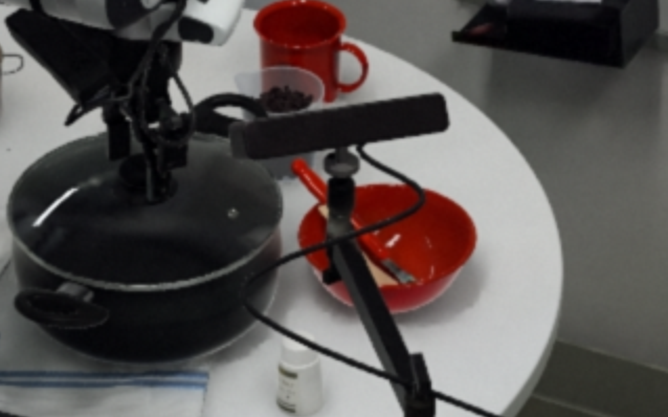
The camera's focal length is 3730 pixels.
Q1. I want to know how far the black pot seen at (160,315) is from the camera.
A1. 3.26 meters.

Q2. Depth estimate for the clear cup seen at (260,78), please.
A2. 3.56 meters.

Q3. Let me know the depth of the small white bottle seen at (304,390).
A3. 3.25 meters.

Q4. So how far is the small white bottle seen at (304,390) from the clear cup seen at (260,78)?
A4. 0.42 meters.

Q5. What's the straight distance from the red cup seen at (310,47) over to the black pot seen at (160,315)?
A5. 0.44 meters.

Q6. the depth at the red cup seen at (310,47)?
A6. 3.60 meters.

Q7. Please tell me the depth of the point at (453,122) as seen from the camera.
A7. 3.63 meters.

